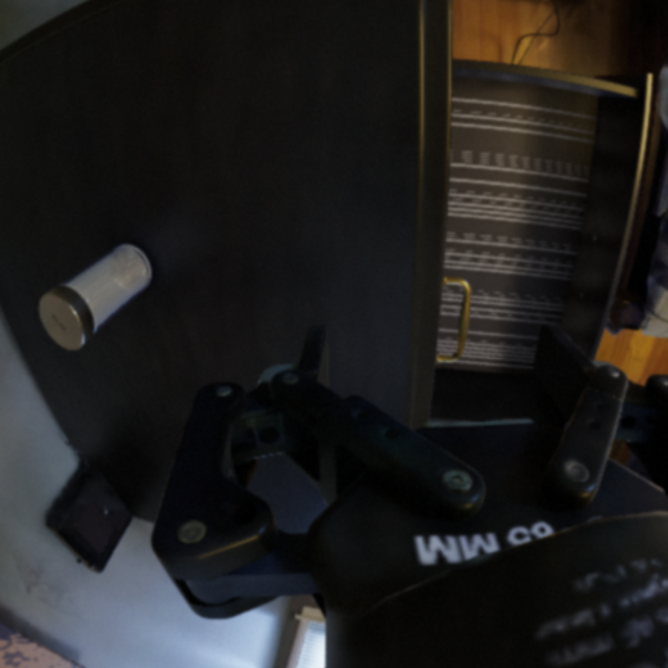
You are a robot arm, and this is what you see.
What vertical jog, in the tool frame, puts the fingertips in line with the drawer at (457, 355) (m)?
0.145m down
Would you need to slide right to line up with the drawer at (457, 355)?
yes
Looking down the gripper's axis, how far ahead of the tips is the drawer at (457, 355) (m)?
0.236m
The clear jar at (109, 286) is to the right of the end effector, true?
no
